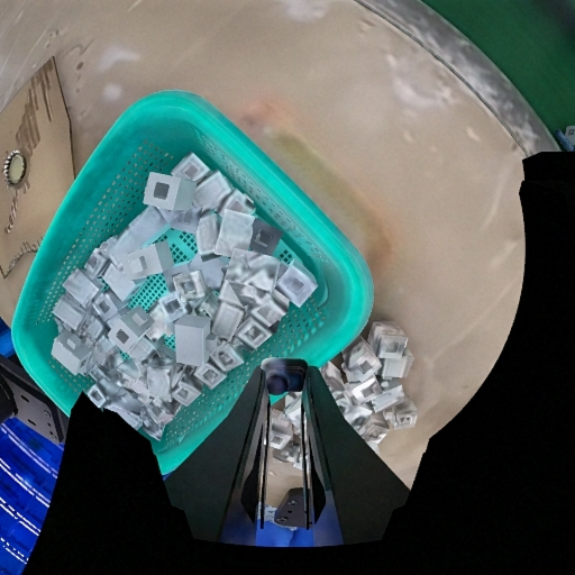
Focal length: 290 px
How far do I need to slide sideways to line up with the metal cap? Use inches. A rough figure will do. Answer in JSON. Use signs: + is right.
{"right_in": -9}
Question for the scene: gripper goes 3 inches ahead in its facing direction — is the metal cap still beyond it? Answer in JSON.
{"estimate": true}
